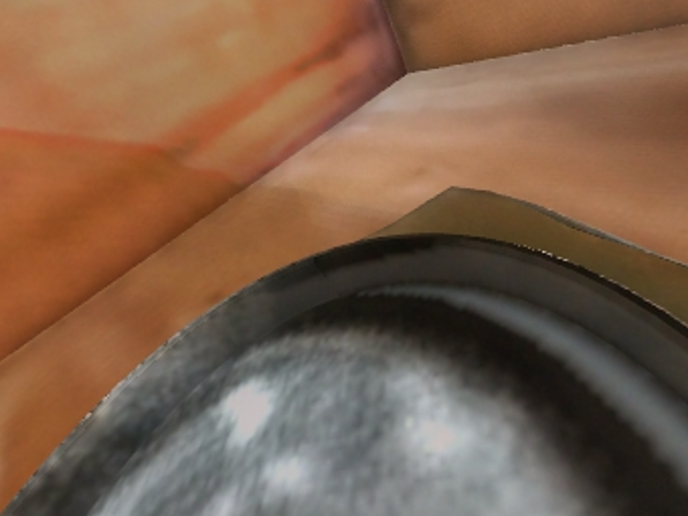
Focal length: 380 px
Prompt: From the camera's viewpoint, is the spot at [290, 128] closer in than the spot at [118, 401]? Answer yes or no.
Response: no

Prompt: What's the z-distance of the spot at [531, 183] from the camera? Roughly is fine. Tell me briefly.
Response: The depth of the spot at [531, 183] is 10 cm.

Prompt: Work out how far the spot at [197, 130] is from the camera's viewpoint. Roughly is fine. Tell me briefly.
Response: The depth of the spot at [197, 130] is 17 cm.

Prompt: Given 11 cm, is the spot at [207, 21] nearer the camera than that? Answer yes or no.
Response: no

